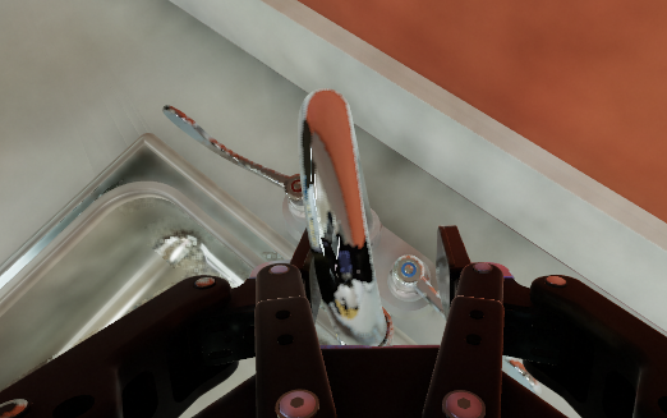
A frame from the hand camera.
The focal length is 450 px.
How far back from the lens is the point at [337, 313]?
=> Approx. 144 millimeters
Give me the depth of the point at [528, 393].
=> Approx. 79 millimeters
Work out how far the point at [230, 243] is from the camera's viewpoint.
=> Approx. 394 millimeters
